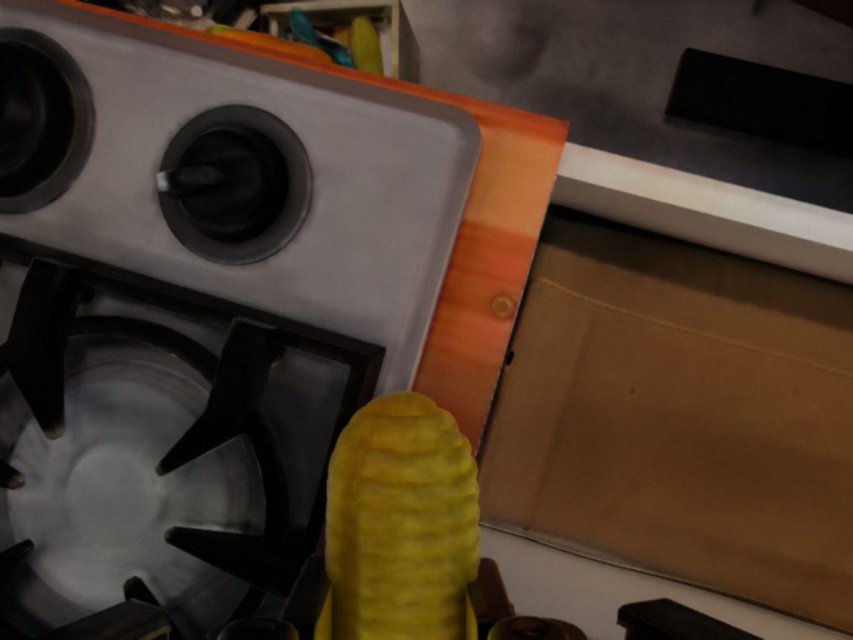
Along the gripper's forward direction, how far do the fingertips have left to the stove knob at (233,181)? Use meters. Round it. I'd say 0.04 m.
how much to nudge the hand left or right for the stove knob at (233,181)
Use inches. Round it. Looks like 2 in to the left.
